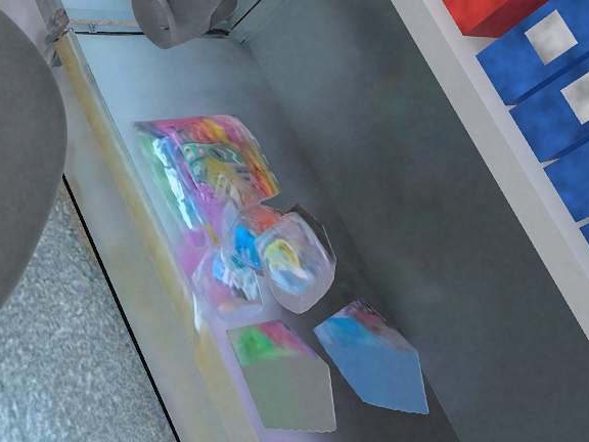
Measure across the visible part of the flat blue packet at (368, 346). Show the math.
Actual size ≈ 19.6 cm
Endpoints: (342, 309), (414, 412)
Size in the image = sqrt((414 - 342)^2 + (412 - 309)^2) = 126 px
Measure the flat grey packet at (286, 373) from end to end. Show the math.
Actual size ≈ 16.0 cm
Endpoints: (266, 322), (310, 431)
Size in the image = sqrt((310 - 266)^2 + (431 - 322)^2) = 118 px
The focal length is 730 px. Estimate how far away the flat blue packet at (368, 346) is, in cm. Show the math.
Distance from the camera = focal length * actual size / size in the image = 730 * 19.6 / 126 = 113.6 cm
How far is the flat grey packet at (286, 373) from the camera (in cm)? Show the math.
Distance from the camera = focal length * actual size / size in the image = 730 * 16.0 / 118 = 99.0 cm
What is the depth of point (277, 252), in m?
1.07
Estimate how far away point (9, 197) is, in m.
0.82
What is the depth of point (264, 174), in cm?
116.7
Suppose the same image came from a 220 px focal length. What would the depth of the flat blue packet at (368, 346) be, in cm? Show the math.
Distance from the camera = focal length * actual size / size in the image = 220 * 19.6 / 126 = 34.2 cm
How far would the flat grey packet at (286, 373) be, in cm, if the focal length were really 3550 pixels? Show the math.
Distance from the camera = focal length * actual size / size in the image = 3550 * 16.0 / 118 = 481.4 cm
